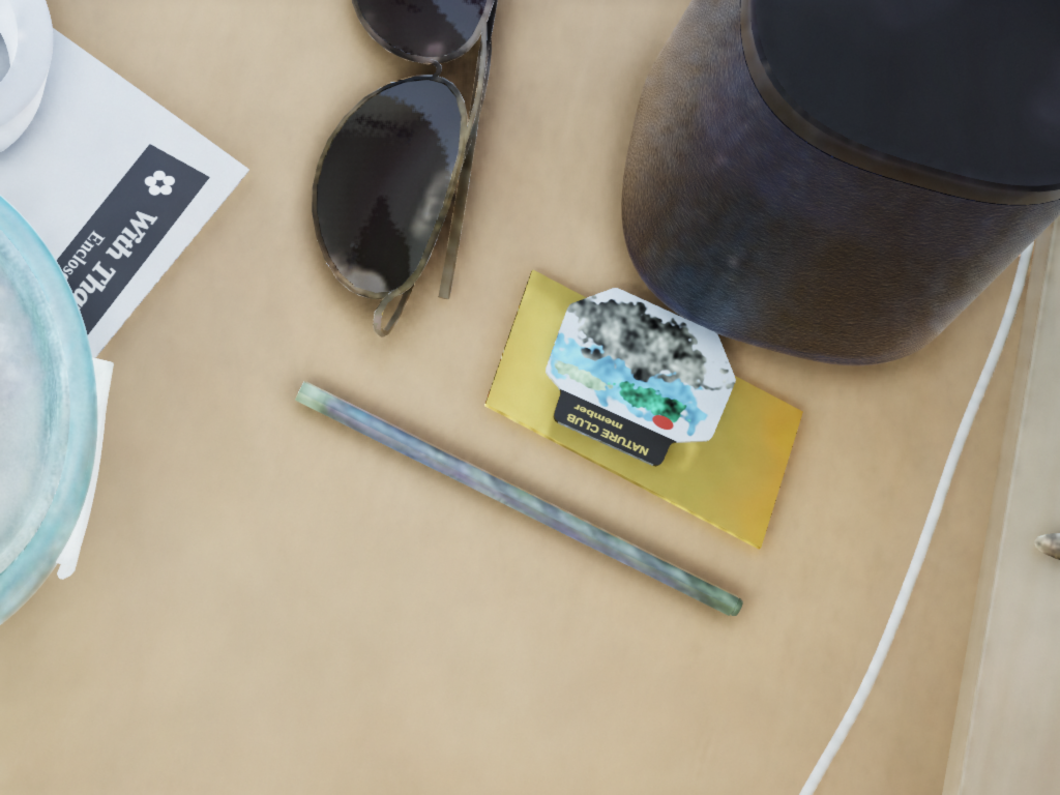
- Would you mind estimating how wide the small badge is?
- roughly 0.058 m
